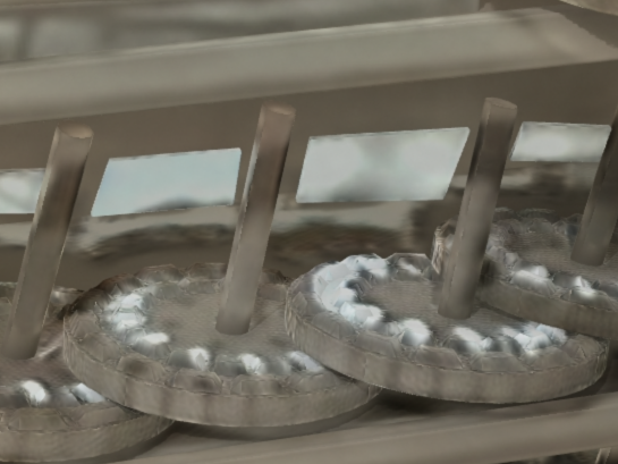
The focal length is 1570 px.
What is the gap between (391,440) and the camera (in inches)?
22.44

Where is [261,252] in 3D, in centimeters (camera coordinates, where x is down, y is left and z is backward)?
(0.8, 1.9, -61.3)

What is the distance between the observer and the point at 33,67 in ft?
1.599

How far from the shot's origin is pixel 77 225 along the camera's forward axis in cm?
79.1

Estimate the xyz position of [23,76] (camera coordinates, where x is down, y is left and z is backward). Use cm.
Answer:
(-4.8, 8.8, -48.7)

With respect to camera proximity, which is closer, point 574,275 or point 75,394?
point 75,394

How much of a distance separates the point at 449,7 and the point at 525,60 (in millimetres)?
62

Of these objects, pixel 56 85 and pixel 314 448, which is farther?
pixel 314 448

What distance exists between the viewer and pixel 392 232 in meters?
0.773

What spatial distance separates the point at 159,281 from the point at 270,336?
63 millimetres

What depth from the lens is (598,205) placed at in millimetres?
660

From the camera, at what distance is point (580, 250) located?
0.668 meters

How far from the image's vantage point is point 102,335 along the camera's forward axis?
1.948 ft

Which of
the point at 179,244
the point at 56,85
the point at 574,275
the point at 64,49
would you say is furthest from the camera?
the point at 179,244

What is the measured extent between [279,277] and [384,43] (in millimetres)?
196

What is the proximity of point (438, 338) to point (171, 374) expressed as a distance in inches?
4.04

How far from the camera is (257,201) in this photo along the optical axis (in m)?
0.603
